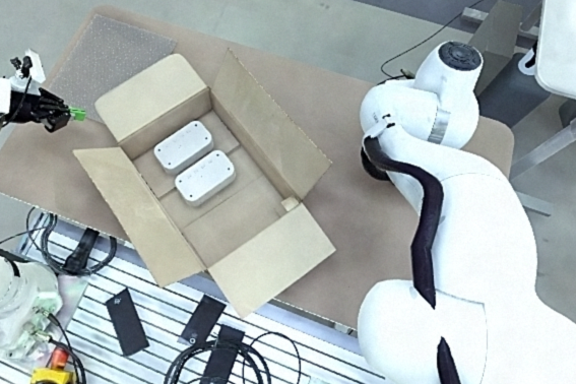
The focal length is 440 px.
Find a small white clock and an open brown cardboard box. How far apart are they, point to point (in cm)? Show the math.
Small white clock: at (205, 174), depth ≈ 102.2 cm
Open brown cardboard box: at (215, 235), depth ≈ 101.4 cm
Offset across the image ≈ 14.1 cm
Depth offset = 102.2 - 101.4 = 0.8 cm
Total distance = √(offset across the image² + depth offset²) = √(14.1² + 0.8²) = 14.1 cm
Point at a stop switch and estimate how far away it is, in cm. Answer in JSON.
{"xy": [53, 381], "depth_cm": 96.9}
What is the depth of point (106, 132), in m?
1.13
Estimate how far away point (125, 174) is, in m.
0.94
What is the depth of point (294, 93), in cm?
115.1
